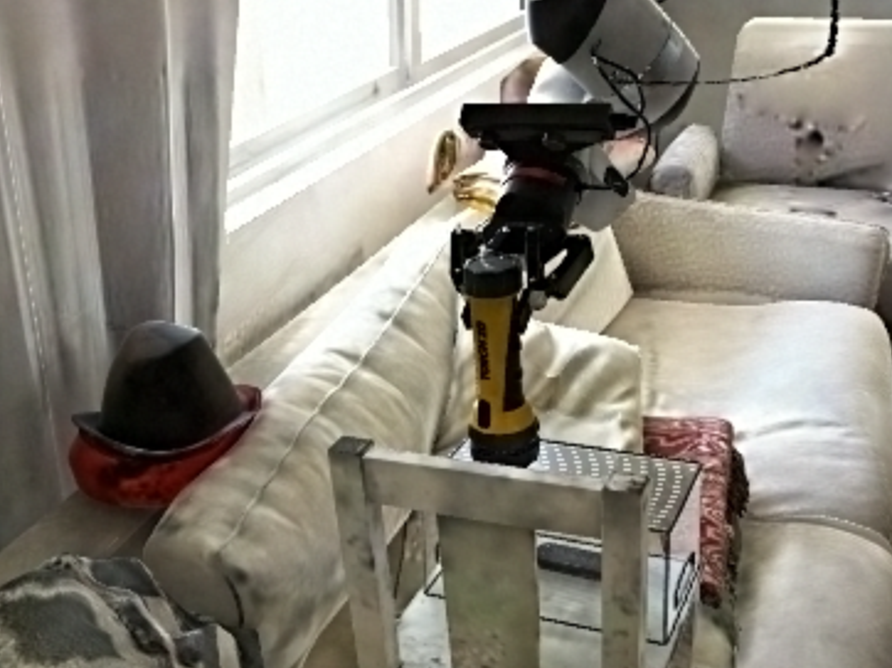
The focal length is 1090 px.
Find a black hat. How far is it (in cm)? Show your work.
Location: (156, 370)
Edge pixels: (113, 361), (222, 436)
Size in the image = √((222 − 113)² + (436 − 361)²) = 132 px
Actual size ≈ 14.3 cm
Distance = focal length × actual size ÷ size in the image = 1090 × 14.3 ÷ 132 = 118.1 cm
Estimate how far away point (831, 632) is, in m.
1.386
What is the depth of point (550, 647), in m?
1.037
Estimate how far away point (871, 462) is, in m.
1.831
